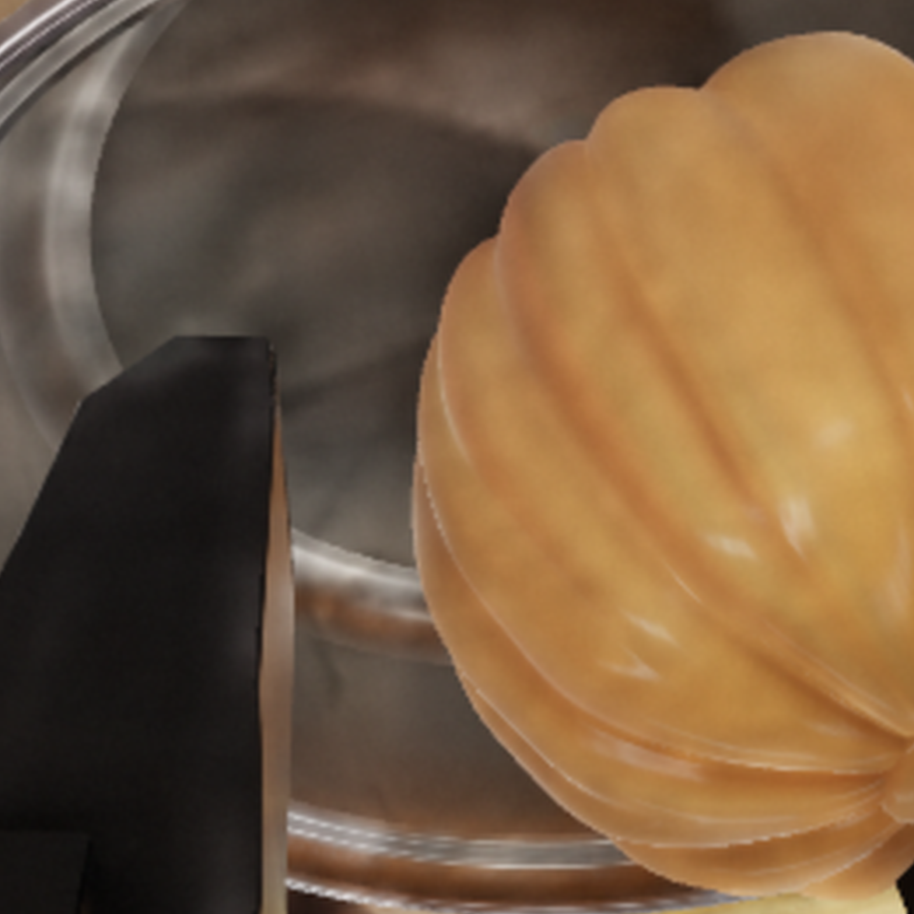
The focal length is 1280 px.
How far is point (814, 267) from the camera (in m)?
0.066
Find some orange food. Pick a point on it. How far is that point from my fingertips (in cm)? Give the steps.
Where the fingertips would meet: at (561, 443), depth ≈ 9.2 cm
Orange food: at (761, 264), depth ≈ 6.6 cm
Forward = object depth - fingertip depth = 6.6 - 9.2 = -2.6 cm
Right of the fingertips ≈ 0.7 cm
Down from the fingertips ≈ -1.1 cm
Straight-line distance = √(forward² + right² + down²) = √((-2.6)² + 0.7² + (-1.1)²) = 2.9 cm
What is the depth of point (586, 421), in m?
0.071
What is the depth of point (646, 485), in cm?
6.8
